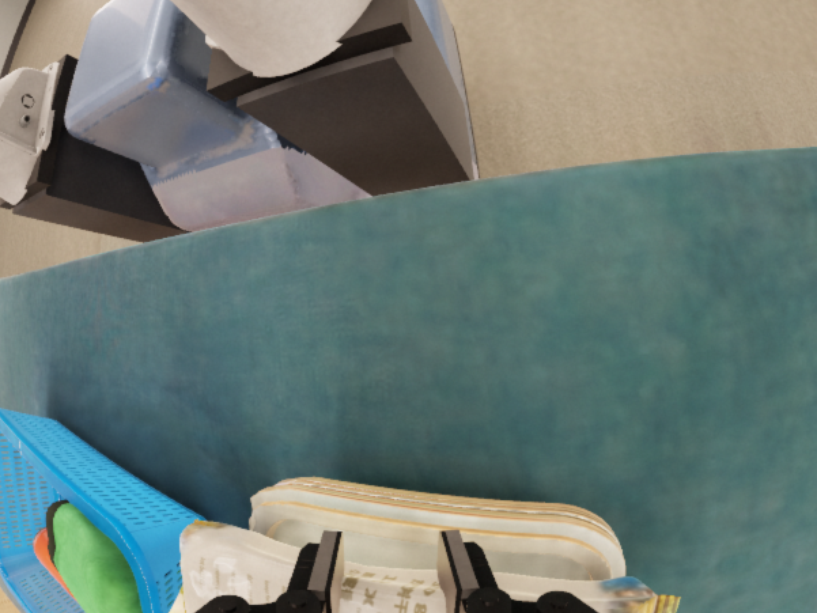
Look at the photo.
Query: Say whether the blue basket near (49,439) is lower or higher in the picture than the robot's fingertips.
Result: In the picture, the blue basket near (49,439) appears higher than the robot's fingertips.
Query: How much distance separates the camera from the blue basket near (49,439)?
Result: 310 mm, roughly.
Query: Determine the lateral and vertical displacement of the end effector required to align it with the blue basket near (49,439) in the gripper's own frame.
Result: You'd move 328 mm left and 63 mm down.
